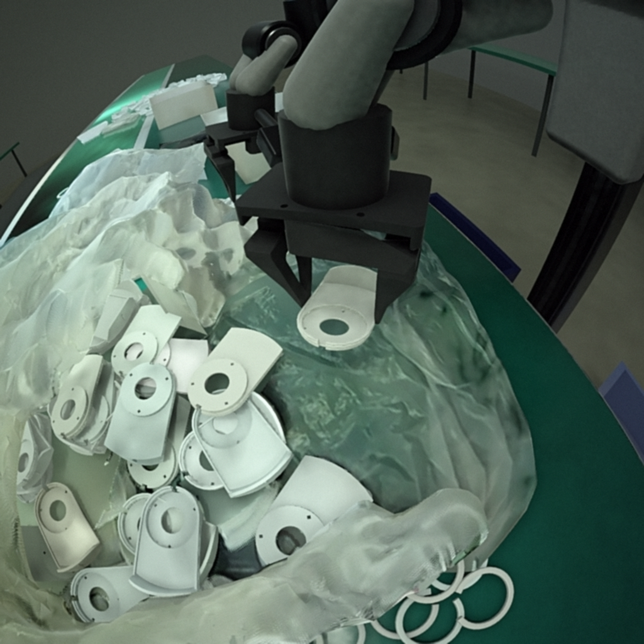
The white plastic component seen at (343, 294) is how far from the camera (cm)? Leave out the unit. 26.9
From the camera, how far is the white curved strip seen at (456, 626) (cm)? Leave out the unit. 14.2
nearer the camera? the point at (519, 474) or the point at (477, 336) point at (519, 474)
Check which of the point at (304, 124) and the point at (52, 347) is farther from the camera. point at (52, 347)
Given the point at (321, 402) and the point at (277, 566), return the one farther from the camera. point at (321, 402)
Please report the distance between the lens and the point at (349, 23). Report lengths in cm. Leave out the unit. 7.9
